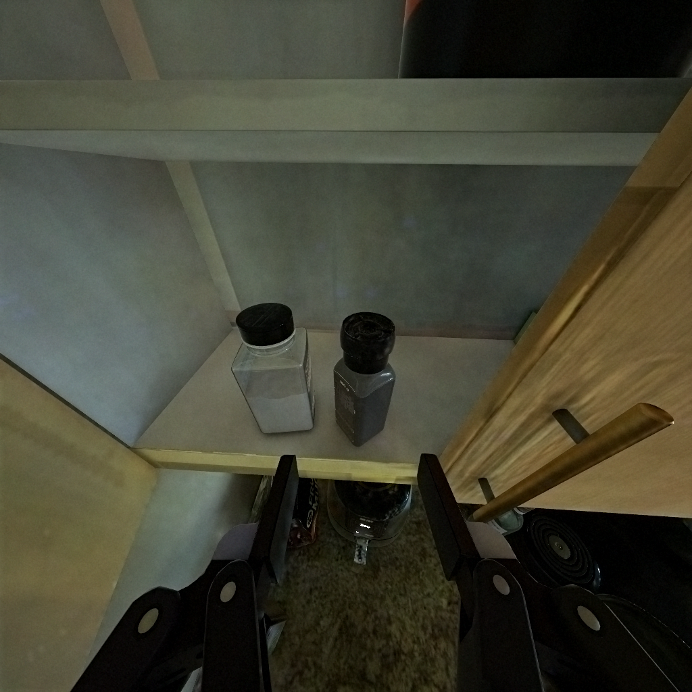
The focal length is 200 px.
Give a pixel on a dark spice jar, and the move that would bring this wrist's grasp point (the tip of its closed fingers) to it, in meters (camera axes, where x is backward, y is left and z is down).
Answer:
[363,414], offset (-0.111, -0.014, 0.015)

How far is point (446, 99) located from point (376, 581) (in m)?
0.970

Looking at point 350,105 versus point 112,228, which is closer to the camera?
point 350,105

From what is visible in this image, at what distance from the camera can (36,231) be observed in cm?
18.1

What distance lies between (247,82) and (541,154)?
0.242 m

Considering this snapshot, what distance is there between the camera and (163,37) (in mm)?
230

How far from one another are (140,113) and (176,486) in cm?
48.8

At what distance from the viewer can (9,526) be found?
154 mm

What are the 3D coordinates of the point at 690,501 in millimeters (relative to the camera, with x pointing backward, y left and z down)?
(-235, -396, 179)

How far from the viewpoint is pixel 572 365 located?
0.386 feet

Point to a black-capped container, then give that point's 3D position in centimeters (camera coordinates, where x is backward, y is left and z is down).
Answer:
(262, 368), at (-20.4, 8.3, 2.3)

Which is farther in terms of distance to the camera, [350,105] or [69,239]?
[69,239]

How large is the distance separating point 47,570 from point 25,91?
1.107 feet

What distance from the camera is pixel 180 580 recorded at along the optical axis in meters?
0.378

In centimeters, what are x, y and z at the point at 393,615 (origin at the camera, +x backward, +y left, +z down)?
(-56.2, -13.1, 74.1)

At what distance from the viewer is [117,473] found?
0.241 m

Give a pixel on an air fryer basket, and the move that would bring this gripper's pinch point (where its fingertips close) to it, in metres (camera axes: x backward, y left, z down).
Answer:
(365, 542), offset (-0.445, -0.048, 0.473)

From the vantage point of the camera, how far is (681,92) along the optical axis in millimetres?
97

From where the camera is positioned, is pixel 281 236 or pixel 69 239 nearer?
pixel 69 239

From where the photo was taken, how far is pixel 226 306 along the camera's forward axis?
443mm
